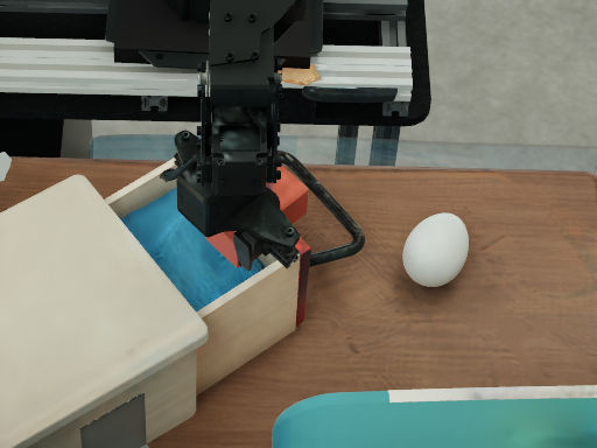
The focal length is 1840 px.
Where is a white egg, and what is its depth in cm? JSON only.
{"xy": [426, 245], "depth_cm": 123.5}
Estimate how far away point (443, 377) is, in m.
1.22
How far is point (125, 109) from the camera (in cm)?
139.0
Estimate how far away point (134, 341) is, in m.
1.11
